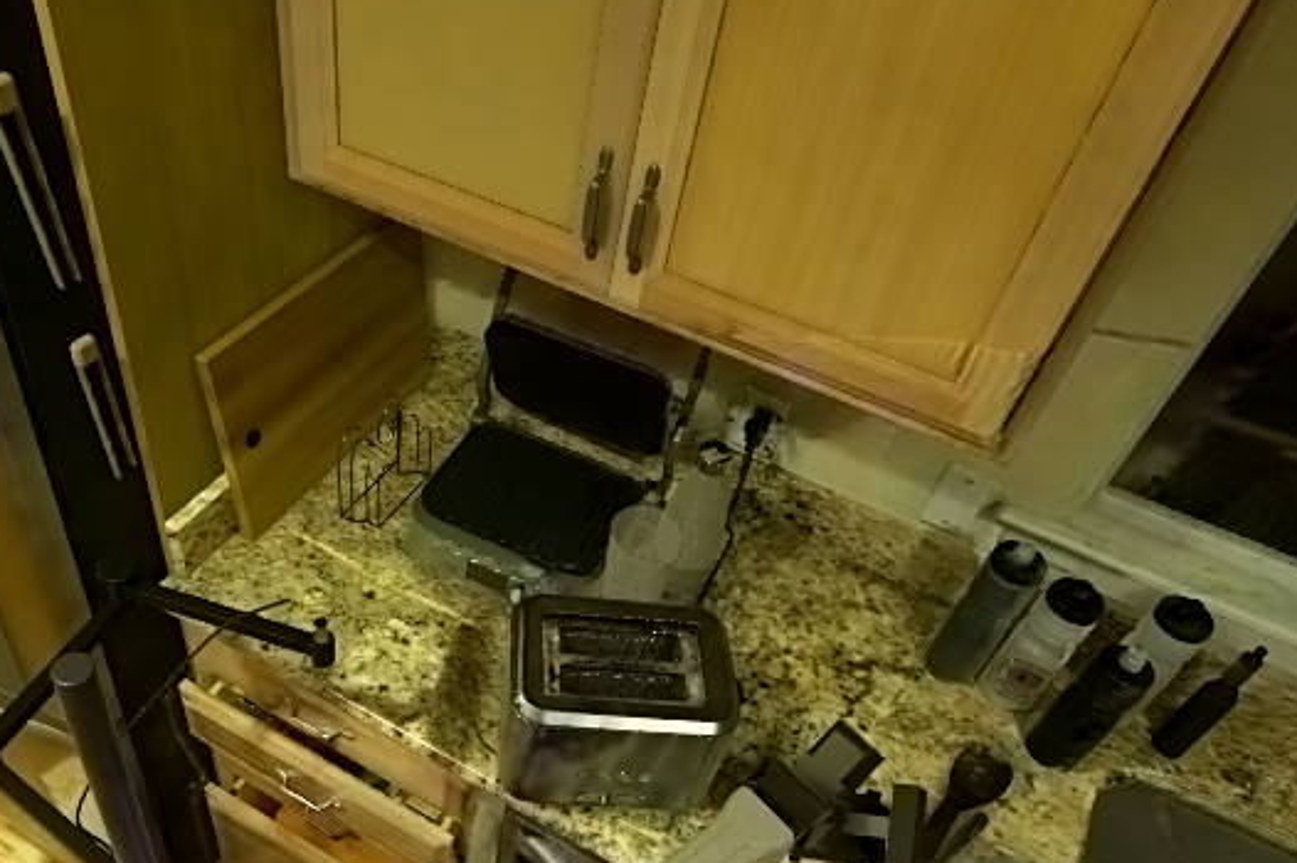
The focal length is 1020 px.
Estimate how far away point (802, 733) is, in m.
1.358
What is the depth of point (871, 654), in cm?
146.2
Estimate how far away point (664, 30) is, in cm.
92.2
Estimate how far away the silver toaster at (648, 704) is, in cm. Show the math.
Physical size ≈ 27.1 cm
Edge pixels: (500, 696), (739, 710)
Apparent size = √((739 - 500)² + (710 - 696)²) = 239 px
Depth = focal length · physical size / apparent size = 1020 · 27.1 / 239 = 115.7 cm
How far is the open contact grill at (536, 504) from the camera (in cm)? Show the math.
Physical size ≈ 37.7 cm
Edge pixels: (500, 598), (600, 345)
Apparent size = √((600 - 500)² + (598 - 345)²) = 272 px
Depth = focal length · physical size / apparent size = 1020 · 37.7 / 272 = 141.4 cm
